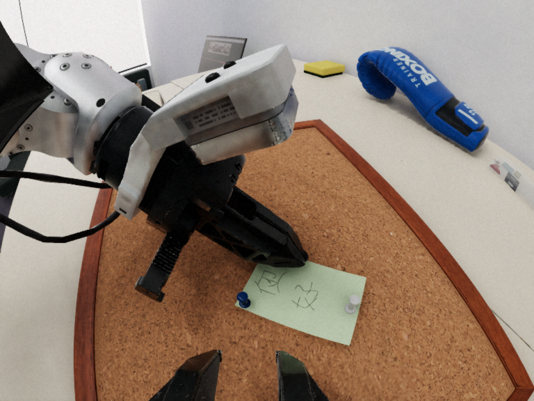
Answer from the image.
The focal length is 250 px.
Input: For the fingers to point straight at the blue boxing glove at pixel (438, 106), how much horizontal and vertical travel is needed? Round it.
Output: Right: 29 cm / up: 21 cm
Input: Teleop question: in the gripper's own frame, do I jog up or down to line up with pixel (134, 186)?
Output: Up
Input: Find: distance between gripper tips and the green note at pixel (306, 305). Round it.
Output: About 7 cm
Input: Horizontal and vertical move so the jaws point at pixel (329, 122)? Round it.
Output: Right: 10 cm / up: 17 cm
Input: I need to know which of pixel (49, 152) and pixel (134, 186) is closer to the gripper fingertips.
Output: Pixel (134, 186)
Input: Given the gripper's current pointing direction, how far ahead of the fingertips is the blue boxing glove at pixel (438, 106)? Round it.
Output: About 25 cm
